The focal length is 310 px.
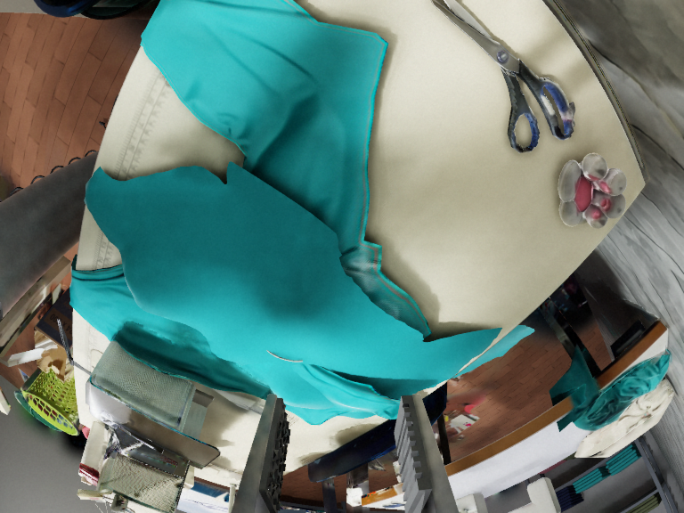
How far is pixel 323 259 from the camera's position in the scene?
272 mm

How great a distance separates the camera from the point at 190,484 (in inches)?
22.00

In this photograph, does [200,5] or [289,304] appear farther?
[289,304]

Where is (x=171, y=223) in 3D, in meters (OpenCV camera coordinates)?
(-0.166, -0.032, 0.269)

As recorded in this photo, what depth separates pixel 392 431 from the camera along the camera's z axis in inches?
19.21

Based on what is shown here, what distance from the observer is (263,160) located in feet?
0.81

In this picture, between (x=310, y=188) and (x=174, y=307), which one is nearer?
(x=310, y=188)

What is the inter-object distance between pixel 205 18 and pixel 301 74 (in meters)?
0.10

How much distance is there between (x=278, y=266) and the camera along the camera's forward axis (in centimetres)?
28.5

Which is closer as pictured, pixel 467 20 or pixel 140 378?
pixel 467 20

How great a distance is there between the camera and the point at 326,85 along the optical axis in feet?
0.70

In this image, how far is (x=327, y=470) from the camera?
0.54 meters

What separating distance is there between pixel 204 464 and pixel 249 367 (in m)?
0.21

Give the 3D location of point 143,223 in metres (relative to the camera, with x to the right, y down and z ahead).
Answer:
(-0.201, -0.033, 0.268)

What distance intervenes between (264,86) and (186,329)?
29.7 centimetres

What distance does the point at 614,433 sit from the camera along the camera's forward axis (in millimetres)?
725

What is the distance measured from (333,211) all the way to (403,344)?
0.18m
